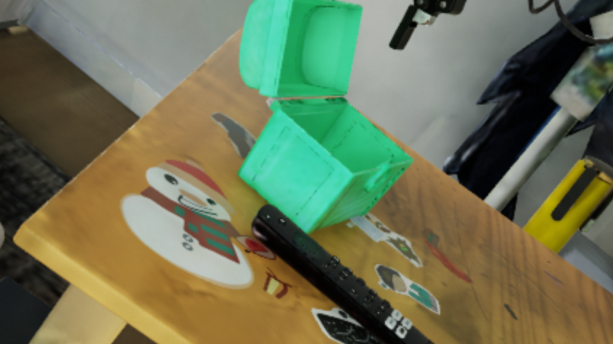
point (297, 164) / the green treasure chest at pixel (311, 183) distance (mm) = 17
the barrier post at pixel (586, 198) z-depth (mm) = 1472
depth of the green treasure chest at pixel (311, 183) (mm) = 744
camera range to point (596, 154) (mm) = 2578
